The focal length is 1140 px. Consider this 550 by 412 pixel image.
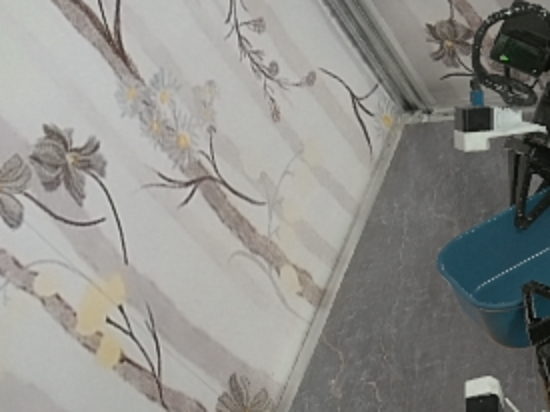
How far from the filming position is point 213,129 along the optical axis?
1.519 metres

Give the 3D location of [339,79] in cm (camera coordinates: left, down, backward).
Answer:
(-9.7, -19.2, -173.6)

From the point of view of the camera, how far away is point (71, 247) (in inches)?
52.16

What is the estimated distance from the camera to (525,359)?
1.363 metres

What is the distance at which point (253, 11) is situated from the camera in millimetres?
1594

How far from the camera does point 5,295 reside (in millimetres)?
1251

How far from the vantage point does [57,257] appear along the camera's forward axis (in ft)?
4.293

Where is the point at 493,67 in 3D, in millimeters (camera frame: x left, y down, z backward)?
(-332, -212, -1728)

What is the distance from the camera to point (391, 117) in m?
1.823

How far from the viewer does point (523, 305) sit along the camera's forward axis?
3.492 feet

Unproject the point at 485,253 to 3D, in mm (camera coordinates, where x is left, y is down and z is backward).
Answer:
(-226, 50, -1216)

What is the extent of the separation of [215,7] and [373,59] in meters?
0.324

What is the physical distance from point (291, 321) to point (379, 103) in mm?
406

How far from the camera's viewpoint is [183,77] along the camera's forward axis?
1481mm
